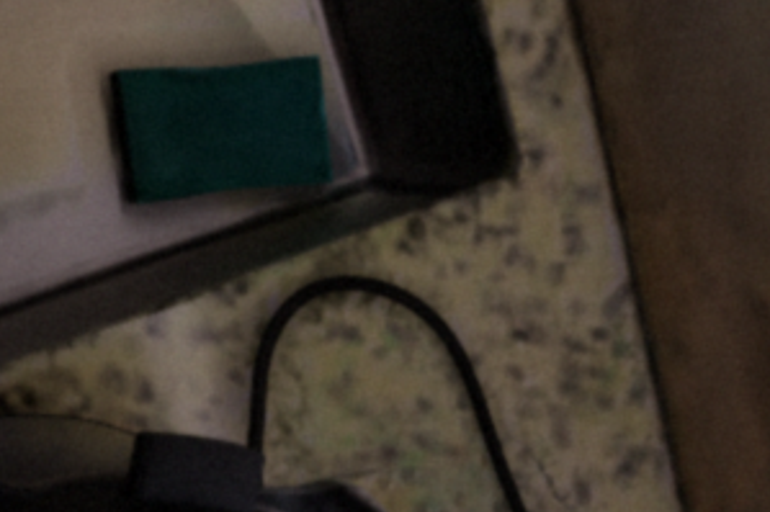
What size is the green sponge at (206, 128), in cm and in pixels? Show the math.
Physical size ≈ 11.5 cm
Endpoints: (118, 138), (326, 116)
Size in the image = √((326 - 118)² + (138 - 116)²) = 209 px
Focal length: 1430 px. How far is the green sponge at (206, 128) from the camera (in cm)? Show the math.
Distance = focal length × physical size / size in the image = 1430 × 11.5 / 209 = 78.7 cm
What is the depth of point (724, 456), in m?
0.720
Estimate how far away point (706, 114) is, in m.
0.643
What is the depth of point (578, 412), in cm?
72.8
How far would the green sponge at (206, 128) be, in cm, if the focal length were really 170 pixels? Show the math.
Distance = focal length × physical size / size in the image = 170 × 11.5 / 209 = 9.4 cm
